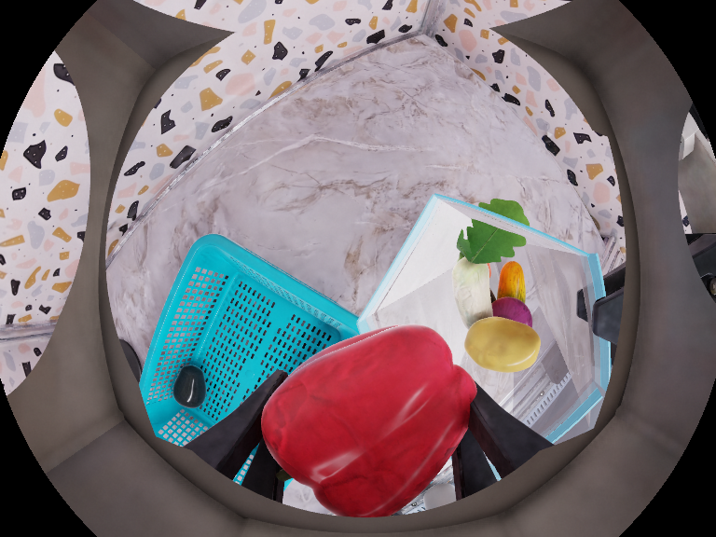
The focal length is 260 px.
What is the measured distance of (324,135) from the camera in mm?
405

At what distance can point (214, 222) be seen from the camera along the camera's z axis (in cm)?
38.4

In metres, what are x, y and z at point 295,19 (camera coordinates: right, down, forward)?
(-0.106, -0.420, 0.280)

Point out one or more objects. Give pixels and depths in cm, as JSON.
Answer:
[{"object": "teal plastic basket", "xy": [223, 256], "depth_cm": 31.4}, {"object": "yellow brown potato", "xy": [494, 336], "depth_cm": 24.5}, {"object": "red food", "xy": [389, 433], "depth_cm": 6.1}, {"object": "long white vegetable", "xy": [487, 241], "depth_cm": 21.5}]

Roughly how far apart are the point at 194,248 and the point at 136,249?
0.816 feet

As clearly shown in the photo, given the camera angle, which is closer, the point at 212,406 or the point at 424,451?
the point at 424,451

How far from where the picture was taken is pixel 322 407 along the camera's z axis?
0.060 metres

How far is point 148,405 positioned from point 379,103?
0.661 metres

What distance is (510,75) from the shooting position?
415 mm

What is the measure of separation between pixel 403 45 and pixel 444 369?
2.177ft

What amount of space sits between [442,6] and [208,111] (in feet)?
1.939

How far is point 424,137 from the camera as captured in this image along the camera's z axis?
0.415m

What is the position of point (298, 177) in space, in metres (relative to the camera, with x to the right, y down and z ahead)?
(-0.097, -0.149, 0.397)

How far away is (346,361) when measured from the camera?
0.070m

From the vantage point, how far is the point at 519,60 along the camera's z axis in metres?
0.361

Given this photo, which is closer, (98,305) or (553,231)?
(98,305)

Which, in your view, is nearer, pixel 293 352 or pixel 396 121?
pixel 293 352

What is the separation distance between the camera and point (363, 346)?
75mm
